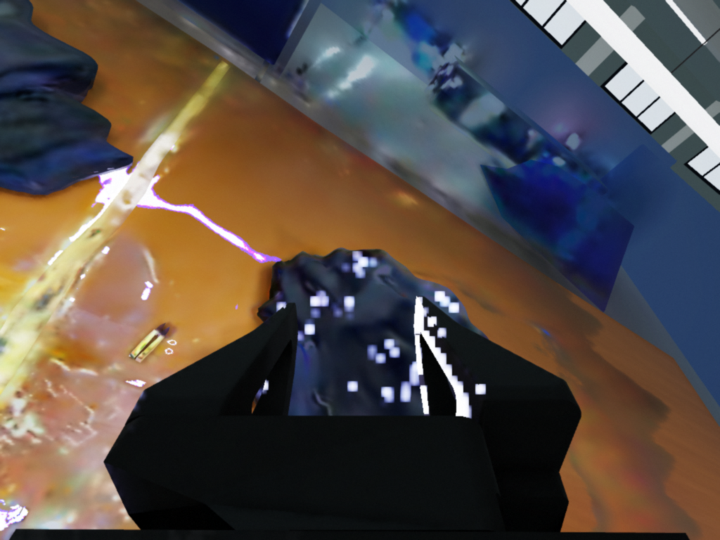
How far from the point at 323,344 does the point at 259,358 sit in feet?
2.99

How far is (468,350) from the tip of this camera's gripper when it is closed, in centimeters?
6.5

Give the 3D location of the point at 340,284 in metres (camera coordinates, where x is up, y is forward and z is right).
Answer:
(-0.037, 1.145, -0.050)

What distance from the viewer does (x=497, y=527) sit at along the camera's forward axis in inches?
2.68

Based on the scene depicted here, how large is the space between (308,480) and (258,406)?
0.07m

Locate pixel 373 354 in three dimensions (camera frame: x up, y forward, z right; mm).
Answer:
(-200, 1049, 31)

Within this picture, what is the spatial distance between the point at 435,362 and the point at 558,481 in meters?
0.06

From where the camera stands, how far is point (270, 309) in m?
1.09

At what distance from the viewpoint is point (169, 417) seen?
8.5 centimetres

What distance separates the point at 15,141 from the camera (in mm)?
907

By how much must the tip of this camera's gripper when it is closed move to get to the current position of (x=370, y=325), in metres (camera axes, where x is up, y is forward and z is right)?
(-0.117, 0.880, 0.027)

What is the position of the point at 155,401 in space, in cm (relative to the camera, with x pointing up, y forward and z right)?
(-2.6, 8.8, -4.1)

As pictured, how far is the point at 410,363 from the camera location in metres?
1.02

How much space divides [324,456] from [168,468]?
1.10 inches

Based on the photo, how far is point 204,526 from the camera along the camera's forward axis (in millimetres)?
98

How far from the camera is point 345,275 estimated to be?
118.0 centimetres

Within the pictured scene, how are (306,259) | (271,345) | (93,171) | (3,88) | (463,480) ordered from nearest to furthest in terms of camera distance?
1. (463,480)
2. (271,345)
3. (3,88)
4. (93,171)
5. (306,259)

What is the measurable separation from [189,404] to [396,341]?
98.9 centimetres

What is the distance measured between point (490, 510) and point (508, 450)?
0.083 ft

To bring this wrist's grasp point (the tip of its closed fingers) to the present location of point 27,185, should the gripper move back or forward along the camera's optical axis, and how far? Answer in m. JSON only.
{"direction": "forward", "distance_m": 0.748}

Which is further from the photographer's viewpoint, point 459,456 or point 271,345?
point 271,345

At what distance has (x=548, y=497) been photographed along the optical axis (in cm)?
9.1

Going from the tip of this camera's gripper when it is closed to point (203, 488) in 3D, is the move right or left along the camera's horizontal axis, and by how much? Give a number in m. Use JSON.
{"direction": "left", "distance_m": 0.026}

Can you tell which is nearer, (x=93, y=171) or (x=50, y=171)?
(x=50, y=171)

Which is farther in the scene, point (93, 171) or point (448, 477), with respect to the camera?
point (93, 171)

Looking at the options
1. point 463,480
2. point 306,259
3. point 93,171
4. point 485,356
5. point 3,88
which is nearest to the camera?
point 463,480

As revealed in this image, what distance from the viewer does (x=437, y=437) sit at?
8.2 centimetres
